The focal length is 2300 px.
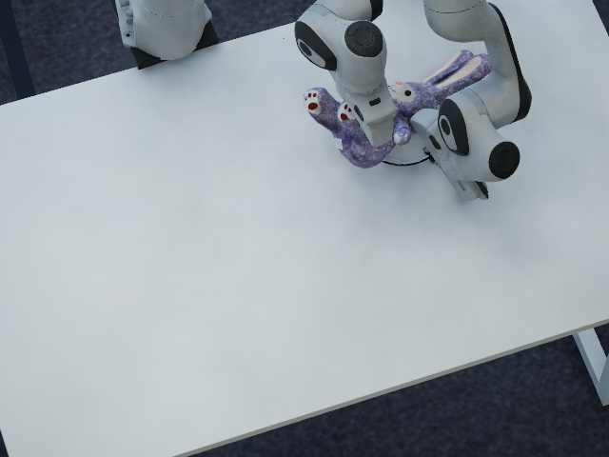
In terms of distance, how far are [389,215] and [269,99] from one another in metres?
0.342

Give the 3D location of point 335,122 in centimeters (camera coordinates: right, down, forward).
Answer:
(5.9, -20.2, 436.2)

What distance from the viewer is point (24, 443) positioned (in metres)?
4.217

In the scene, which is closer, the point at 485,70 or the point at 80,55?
the point at 485,70

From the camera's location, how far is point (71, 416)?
167.07 inches

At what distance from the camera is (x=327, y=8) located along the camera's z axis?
410.1cm

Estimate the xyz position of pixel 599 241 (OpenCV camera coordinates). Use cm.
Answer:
(57.3, 2.5, 445.1)

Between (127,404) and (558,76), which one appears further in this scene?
(558,76)

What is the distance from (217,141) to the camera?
4.501 meters

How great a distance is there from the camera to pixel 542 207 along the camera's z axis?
14.687 feet

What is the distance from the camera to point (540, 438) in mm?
5072

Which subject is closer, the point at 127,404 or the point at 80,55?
the point at 127,404

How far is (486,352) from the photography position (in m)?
4.340

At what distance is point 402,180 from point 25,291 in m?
0.765

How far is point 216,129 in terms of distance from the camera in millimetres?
4512

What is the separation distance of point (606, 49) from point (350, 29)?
0.793m

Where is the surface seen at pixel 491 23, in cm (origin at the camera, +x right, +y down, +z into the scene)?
(33.6, -36.9, 413.0)

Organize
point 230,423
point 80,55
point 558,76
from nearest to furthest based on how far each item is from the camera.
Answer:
point 230,423 → point 558,76 → point 80,55

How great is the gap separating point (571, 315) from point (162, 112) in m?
0.894

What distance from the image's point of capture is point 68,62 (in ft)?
17.759

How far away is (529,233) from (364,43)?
0.625 meters

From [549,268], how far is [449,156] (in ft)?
1.014

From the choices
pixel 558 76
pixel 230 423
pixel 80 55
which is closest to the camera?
pixel 230 423
